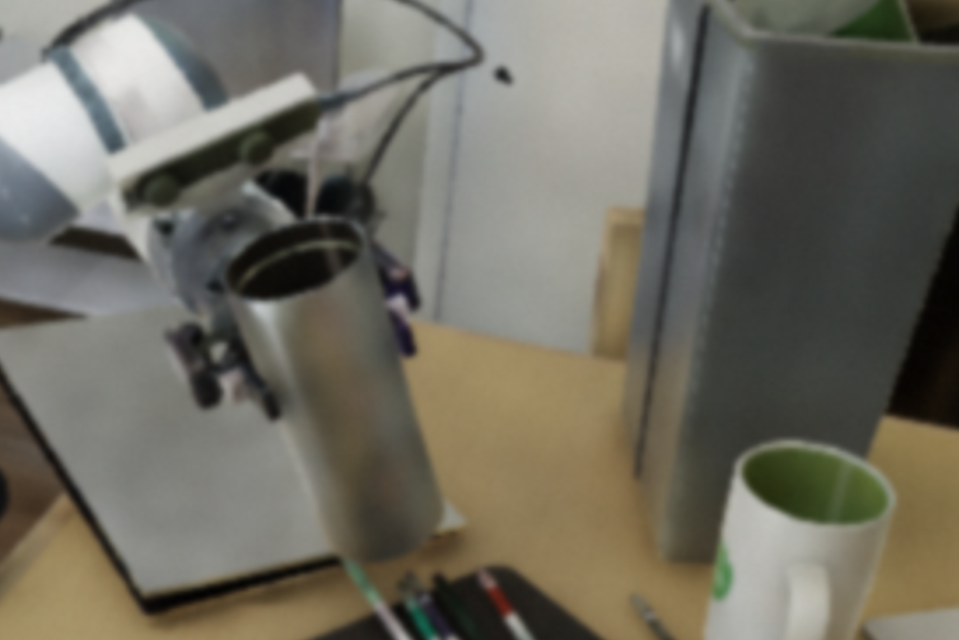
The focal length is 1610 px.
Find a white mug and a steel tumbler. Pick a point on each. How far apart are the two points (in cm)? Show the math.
White mug: pixel (778, 599), depth ≈ 86.8 cm
Steel tumbler: pixel (344, 393), depth ≈ 85.6 cm
Offset in the image plane ≈ 26.0 cm
Depth offset = 86.8 - 85.6 = 1.2 cm
Total distance = √(offset in the image plane² + depth offset²) = √(26.0² + 1.2²) = 26.0 cm
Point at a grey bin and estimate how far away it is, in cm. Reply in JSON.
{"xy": [726, 340], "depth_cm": 95.9}
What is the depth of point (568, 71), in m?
2.59
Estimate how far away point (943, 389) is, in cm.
135.1
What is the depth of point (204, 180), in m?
0.97
